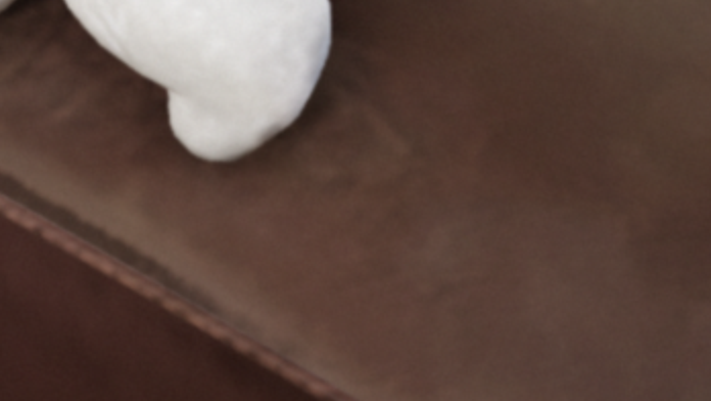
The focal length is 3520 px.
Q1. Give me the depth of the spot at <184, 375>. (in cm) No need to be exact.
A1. 85 cm.

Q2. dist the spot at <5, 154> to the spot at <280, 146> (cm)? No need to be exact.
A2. 7 cm.

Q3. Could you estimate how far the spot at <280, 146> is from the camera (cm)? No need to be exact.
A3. 87 cm.

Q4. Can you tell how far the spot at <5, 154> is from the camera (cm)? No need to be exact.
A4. 87 cm.

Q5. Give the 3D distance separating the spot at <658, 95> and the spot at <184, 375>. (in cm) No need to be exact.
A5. 15 cm.

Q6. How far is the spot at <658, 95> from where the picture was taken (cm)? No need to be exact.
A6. 90 cm.

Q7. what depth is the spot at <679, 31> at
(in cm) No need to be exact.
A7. 93 cm.

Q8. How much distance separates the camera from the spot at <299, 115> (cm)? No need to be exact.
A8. 88 cm.

